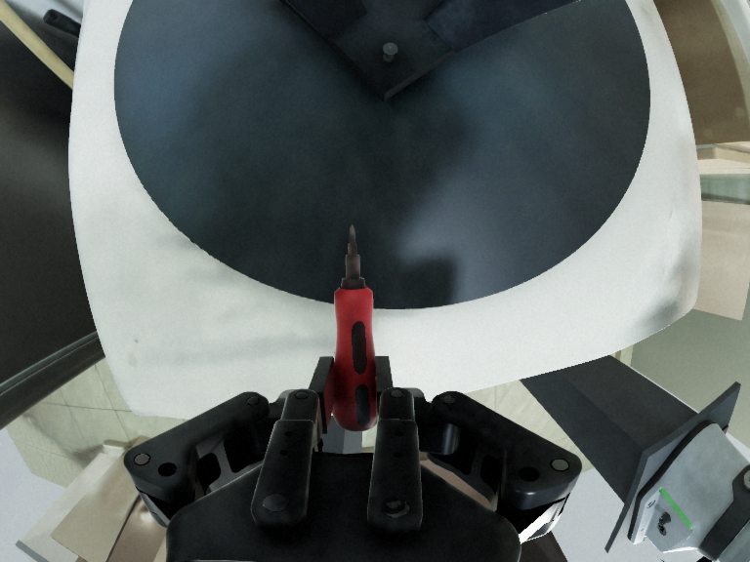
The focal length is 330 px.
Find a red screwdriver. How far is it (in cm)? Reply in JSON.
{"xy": [348, 388], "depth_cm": 14.9}
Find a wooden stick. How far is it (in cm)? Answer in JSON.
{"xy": [68, 79], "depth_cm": 27.0}
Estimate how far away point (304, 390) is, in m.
0.12
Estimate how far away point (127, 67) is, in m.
0.15
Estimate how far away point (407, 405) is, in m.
0.10
